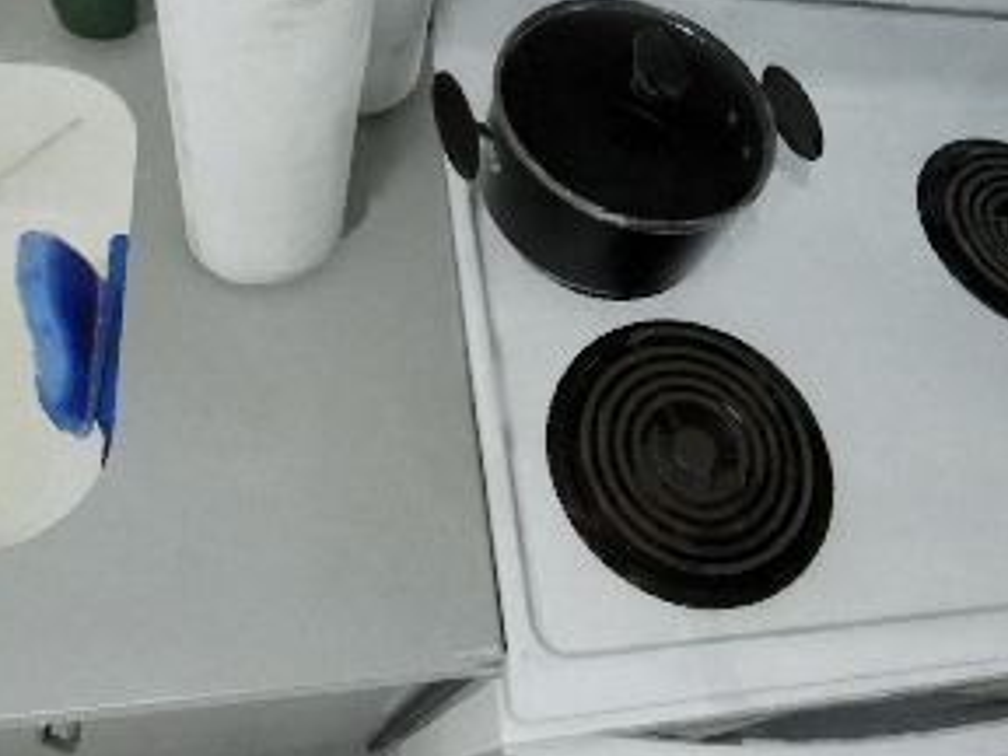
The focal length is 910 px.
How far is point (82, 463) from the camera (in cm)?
77.9
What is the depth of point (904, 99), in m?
0.97
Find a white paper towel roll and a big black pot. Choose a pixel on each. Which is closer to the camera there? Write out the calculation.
White paper towel roll: pixel (288, 75), depth ≈ 50.4 cm
Big black pot: pixel (593, 253), depth ≈ 68.8 cm
Compare the depths: 50.4 < 68.8
Answer: white paper towel roll
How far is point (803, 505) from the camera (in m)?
0.70
